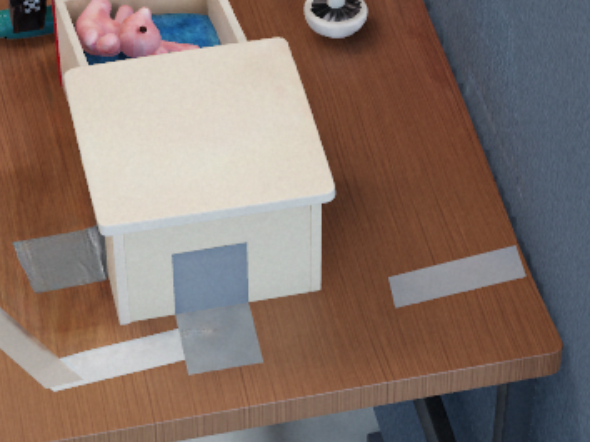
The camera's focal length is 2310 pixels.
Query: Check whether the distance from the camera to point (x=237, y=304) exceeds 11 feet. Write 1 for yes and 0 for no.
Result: 0
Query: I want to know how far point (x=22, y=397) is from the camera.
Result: Around 4.8 feet.
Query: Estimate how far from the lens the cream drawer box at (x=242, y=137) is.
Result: Around 4.8 feet.
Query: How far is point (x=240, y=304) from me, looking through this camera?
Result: Around 5.0 feet.
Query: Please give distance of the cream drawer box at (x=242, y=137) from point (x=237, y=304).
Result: Around 0.4 feet.
